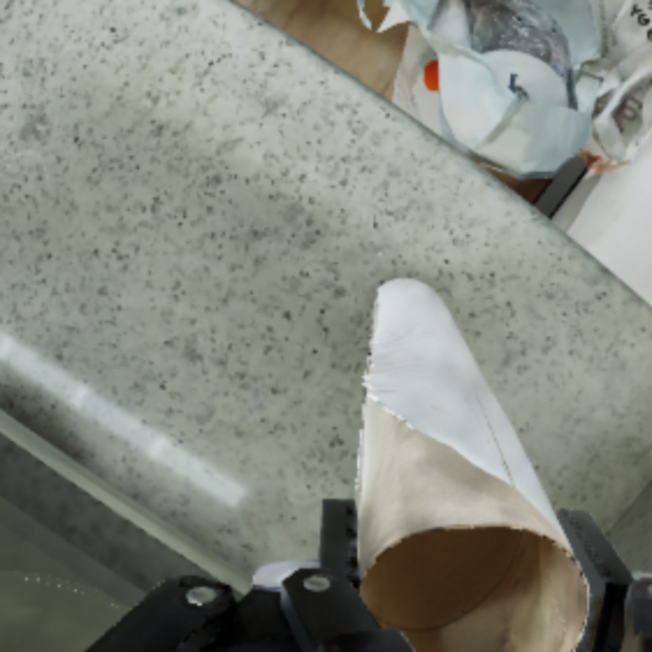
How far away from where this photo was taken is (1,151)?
1.291 ft

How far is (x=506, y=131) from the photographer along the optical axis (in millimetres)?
790

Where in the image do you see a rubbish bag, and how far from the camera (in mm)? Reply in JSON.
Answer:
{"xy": [472, 91], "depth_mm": 794}

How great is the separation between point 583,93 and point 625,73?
0.221ft

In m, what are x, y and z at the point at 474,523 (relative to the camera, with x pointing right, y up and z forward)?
(0.026, -0.034, 0.127)

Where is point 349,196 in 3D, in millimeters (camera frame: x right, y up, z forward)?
(12, 68, 394)

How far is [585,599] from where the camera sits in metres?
0.13

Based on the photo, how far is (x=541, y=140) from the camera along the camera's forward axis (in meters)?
0.80

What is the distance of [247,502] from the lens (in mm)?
422

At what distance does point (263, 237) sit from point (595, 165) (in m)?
0.78

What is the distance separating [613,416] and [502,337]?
8.1 centimetres

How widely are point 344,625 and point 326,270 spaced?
1.003 feet

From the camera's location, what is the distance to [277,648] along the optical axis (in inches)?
4.33

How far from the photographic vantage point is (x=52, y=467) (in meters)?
0.37

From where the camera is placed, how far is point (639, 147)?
899 millimetres
